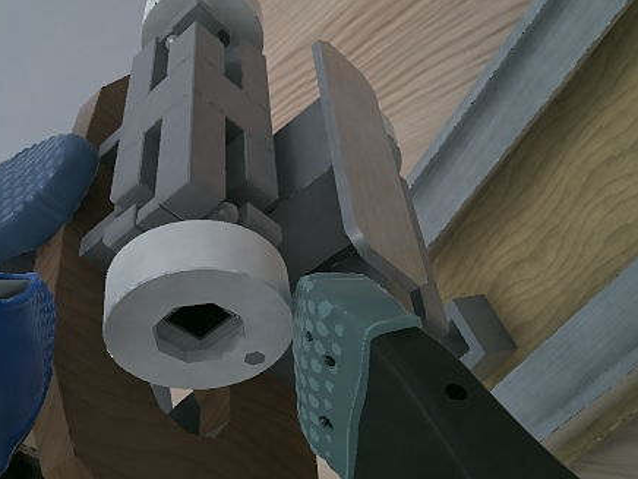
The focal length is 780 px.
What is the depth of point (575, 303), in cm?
30.2
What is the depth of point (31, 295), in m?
0.119
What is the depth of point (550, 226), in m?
0.311
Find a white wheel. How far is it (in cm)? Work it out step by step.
Location: (174, 273)
Edges: (104, 339), (286, 272)
Size in the image = sqrt((286 - 104)**2 + (339 - 272)**2) = 194 px
Actual size ~ 3.2 cm
Depth = focal length * actual size / size in the image = 780 * 3.2 / 194 = 12.9 cm
